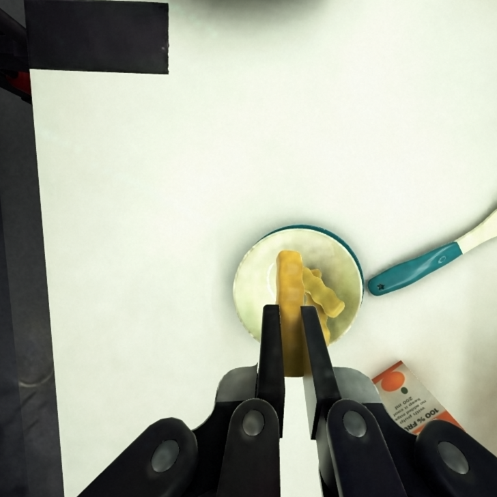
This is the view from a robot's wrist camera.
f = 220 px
How much do the fingers need to go left or right to get in line with the toy fry at (314,285) (centimeters)? -> Something like 2 centimeters right.
Is the toy fry at (314,285) still farther away than 3 centimeters along the line the tool tip is pointing? Return a boolean. -> true
